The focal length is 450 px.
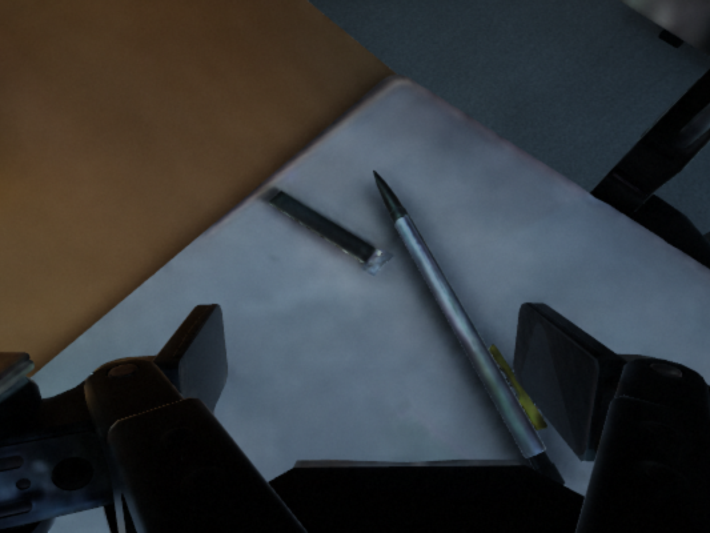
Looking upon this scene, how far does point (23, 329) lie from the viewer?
8.08 inches

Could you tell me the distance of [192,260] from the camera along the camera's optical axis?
0.210 meters

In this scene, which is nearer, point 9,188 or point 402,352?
point 402,352

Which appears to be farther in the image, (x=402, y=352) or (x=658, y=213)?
(x=658, y=213)

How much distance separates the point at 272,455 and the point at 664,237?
0.185 meters

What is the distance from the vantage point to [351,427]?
17.3cm

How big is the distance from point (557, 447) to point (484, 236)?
0.283 ft

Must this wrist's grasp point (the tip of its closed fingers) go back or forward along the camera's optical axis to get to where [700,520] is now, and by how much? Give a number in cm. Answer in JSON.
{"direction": "back", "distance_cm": 9.2}

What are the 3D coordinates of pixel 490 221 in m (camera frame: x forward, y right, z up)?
(0.202, 0.059, 0.020)

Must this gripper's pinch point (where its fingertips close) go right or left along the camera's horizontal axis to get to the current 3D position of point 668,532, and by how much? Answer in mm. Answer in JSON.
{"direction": "right", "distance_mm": 23}

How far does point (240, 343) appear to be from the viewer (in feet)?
0.626

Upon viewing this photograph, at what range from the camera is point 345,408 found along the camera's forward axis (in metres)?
0.176

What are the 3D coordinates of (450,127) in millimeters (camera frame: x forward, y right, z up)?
(225, 47, 68)

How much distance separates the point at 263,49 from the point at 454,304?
7.24 inches

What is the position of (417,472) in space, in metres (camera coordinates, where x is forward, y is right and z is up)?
(0.058, 0.008, -0.026)

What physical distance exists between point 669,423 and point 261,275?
0.167m

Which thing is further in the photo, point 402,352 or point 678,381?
point 402,352

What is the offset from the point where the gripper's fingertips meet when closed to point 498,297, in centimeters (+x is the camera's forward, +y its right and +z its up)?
(5.3, 5.4, 0.4)

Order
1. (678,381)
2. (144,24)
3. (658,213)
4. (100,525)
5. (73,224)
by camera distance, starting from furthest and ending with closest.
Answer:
(144,24) → (73,224) → (658,213) → (100,525) → (678,381)

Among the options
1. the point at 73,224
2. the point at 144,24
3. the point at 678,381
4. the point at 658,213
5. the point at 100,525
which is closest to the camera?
the point at 678,381

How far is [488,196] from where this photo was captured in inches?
8.15

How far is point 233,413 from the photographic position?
0.179 meters

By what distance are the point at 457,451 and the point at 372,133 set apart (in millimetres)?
150

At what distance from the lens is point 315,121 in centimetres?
24.1

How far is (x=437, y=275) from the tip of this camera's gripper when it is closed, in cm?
5.9

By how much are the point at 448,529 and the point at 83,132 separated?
0.268 metres

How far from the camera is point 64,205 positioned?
0.226 m
